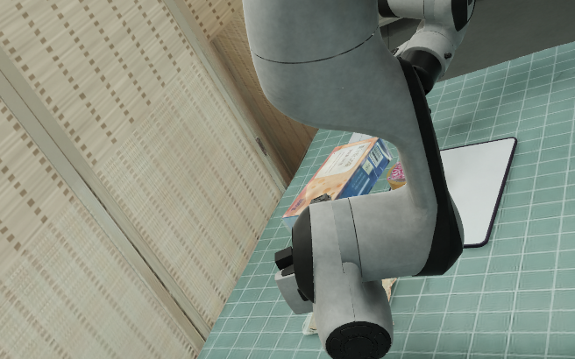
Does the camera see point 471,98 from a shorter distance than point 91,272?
no
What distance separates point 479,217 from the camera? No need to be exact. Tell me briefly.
I'd estimate 1.07 m.
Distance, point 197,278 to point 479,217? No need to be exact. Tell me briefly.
Somewhere around 0.53 m.
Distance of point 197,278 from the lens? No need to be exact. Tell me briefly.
1.18 m.
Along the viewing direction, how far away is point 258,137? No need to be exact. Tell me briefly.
Maybe 1.45 m.
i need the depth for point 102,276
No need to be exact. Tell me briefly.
It's 0.98 m away.
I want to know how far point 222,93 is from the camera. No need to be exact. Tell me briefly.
Its depth is about 1.38 m.
